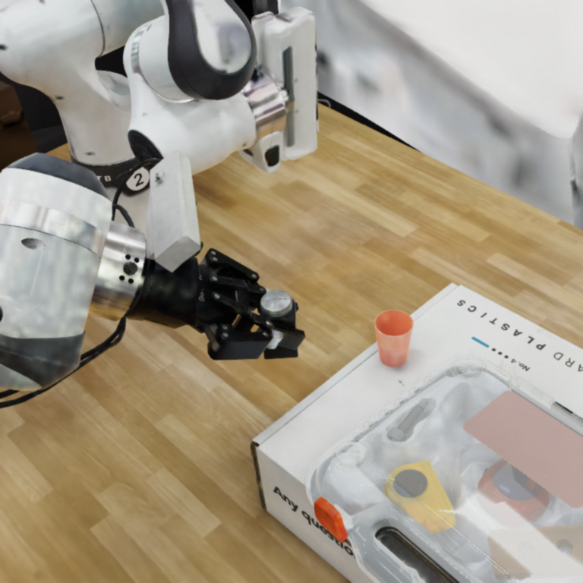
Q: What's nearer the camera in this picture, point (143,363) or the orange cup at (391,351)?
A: the orange cup at (391,351)
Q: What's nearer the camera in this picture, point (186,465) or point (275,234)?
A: point (186,465)
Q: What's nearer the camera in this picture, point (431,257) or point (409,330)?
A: point (409,330)
